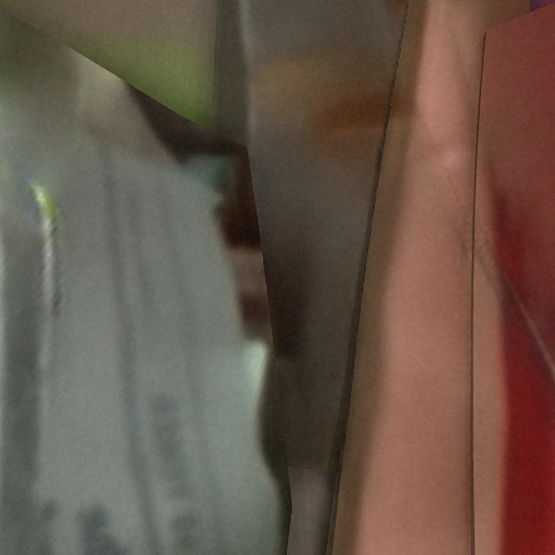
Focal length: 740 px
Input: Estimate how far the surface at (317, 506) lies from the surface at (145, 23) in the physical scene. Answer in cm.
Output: Somewhere around 13.8 centimeters.
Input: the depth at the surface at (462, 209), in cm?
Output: Its depth is about 19.5 centimeters.
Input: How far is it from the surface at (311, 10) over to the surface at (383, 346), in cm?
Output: Close to 9.7 centimeters.
